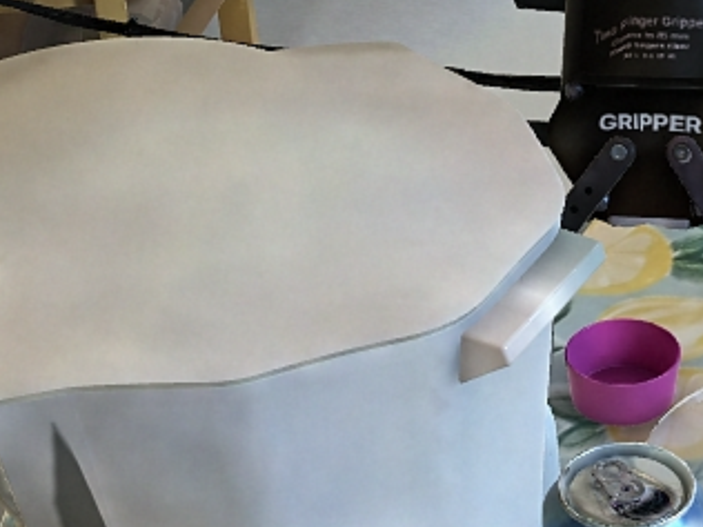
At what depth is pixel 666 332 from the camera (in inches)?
39.98

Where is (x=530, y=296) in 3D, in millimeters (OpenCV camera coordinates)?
(52, 10, 584)

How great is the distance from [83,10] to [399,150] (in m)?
1.499

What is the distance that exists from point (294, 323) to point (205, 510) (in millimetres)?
67

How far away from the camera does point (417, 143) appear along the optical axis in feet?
2.067

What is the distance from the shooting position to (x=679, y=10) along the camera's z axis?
0.731 meters

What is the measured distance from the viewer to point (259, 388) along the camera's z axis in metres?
0.555

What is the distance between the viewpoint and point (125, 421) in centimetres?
56.6

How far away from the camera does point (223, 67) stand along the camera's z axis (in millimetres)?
680

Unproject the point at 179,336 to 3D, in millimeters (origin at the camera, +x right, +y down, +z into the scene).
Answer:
(-48, 21, 561)

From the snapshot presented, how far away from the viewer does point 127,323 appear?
0.567m

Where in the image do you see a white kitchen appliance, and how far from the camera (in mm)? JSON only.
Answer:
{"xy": [292, 463], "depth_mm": 576}

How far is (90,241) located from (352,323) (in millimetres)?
88

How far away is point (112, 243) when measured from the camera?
1.943 feet

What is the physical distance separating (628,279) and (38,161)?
543 millimetres
